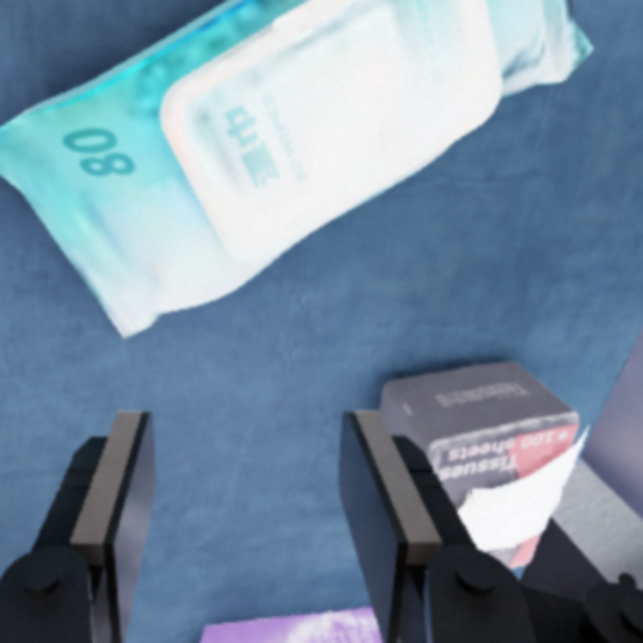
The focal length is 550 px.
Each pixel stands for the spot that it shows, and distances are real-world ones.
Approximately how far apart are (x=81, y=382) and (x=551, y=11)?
0.24 metres

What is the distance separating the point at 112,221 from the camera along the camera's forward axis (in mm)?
168

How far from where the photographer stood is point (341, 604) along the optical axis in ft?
1.40

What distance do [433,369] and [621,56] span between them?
17.6 cm

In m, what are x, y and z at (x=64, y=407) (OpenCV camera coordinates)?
(-0.122, 0.039, 0.245)

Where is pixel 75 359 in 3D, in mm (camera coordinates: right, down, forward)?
(-112, 16, 234)

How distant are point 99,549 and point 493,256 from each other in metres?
0.25

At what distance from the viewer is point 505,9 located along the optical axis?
17.0 cm

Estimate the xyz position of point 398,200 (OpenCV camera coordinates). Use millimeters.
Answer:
(32, -57, 255)

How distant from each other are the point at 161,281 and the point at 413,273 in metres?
0.14

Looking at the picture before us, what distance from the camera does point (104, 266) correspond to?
7.25 inches

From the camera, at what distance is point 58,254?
0.20 m

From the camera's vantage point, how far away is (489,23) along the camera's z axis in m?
0.17

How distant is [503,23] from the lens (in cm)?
17.2

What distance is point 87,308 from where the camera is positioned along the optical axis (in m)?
0.22

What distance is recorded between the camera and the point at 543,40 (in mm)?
193
